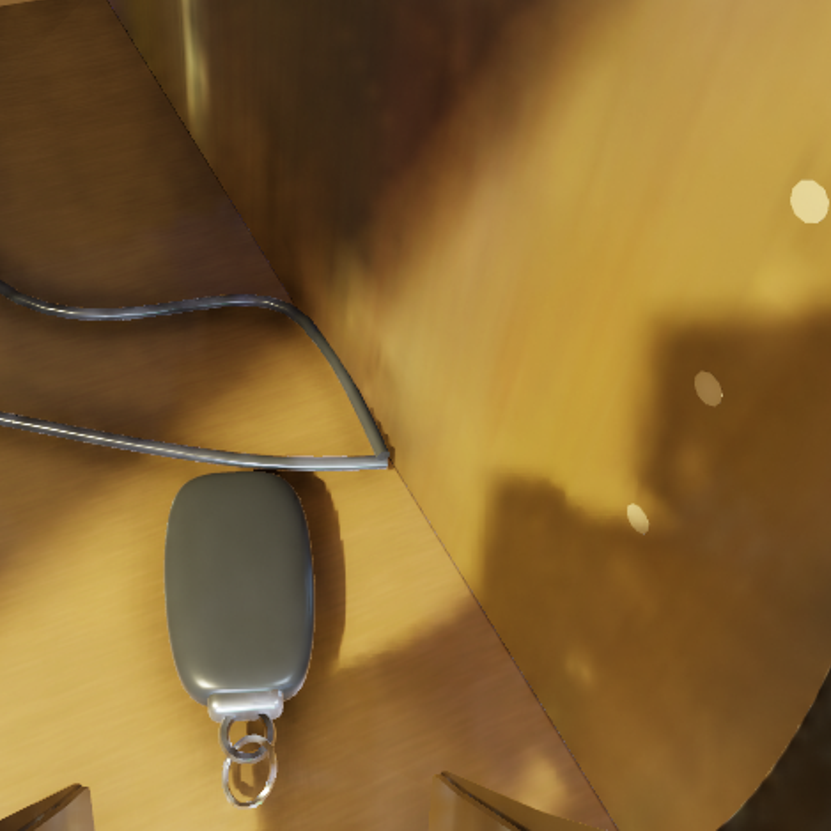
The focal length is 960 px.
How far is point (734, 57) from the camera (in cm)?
11.0
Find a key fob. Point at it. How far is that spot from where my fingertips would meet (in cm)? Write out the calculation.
Where the fingertips would meet: pixel (262, 801), depth: about 15.0 cm
Key fob: pixel (215, 617), depth: about 19.8 cm
Forward = object depth - fingertip depth = 19.8 - 15.0 = 4.8 cm
Right of the fingertips: about -1.1 cm
Down from the fingertips: about -1.4 cm
Total distance = sqrt(forward^2 + right^2 + down^2) = sqrt(4.8^2 + (-1.1)^2 + (-1.4)^2) = 5.1 cm
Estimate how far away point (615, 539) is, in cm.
15.9
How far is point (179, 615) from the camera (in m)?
0.200
